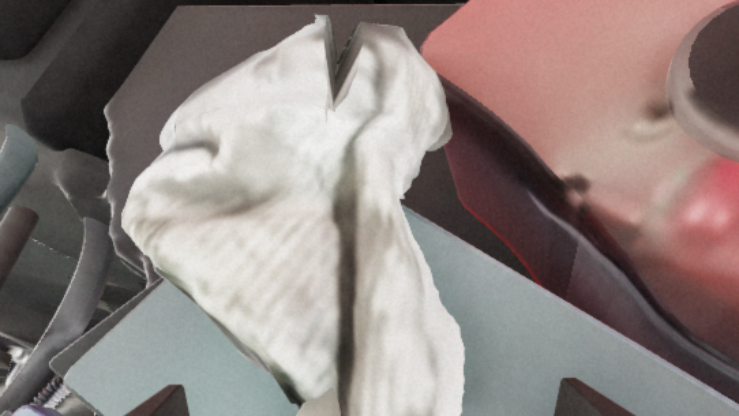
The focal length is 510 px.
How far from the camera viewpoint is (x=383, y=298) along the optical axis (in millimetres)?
101

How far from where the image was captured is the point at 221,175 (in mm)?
118

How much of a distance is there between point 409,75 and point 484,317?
72mm

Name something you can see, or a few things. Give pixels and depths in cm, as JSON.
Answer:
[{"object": "white dirty rag", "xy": [254, 197], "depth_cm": 12.4}]

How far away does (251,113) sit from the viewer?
12.0cm

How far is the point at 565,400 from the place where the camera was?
10.1cm

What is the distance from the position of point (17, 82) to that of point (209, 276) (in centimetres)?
40.4

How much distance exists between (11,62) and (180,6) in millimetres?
144

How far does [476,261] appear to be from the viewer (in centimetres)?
15.6

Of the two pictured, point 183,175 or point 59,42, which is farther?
point 59,42

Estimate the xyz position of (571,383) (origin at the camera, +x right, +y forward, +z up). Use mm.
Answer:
(40, 98, -35)

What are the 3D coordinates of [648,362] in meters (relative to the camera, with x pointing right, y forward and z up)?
(0.074, 0.132, -0.041)

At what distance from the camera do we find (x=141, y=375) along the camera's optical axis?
0.166 m

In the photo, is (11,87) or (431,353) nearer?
(431,353)

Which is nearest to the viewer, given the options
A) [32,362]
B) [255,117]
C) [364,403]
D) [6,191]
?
[364,403]

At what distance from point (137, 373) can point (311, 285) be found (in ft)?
0.295

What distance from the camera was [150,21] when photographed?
45.3 cm

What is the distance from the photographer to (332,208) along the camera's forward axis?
12.9 centimetres
